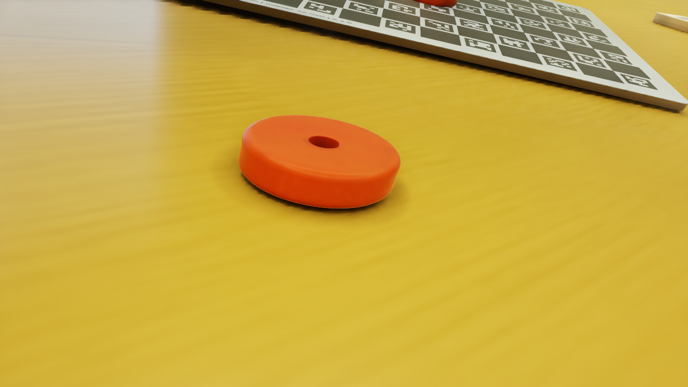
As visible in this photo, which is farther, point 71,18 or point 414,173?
point 71,18

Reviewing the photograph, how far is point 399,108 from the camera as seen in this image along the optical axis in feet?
0.69

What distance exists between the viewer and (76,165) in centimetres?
13.0

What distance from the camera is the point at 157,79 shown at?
0.619 feet

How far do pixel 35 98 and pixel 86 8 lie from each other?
0.11 metres

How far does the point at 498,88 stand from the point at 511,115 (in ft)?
0.12

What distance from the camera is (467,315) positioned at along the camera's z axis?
10.9 centimetres

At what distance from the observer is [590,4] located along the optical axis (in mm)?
716

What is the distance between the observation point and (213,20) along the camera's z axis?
0.27 meters

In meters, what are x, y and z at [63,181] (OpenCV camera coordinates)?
(-0.056, -0.002, 0.123)

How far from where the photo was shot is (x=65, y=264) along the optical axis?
100 mm

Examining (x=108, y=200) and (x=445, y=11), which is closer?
(x=108, y=200)

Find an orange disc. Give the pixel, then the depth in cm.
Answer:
(289,155), 13.3 cm

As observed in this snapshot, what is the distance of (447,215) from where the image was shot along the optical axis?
0.471ft

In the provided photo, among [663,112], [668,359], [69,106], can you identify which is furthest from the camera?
[663,112]

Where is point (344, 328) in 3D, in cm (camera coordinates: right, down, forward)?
(0.0, 2.2, 9.9)

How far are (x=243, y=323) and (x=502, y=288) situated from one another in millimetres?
52

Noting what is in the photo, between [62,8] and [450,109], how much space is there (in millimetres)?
156
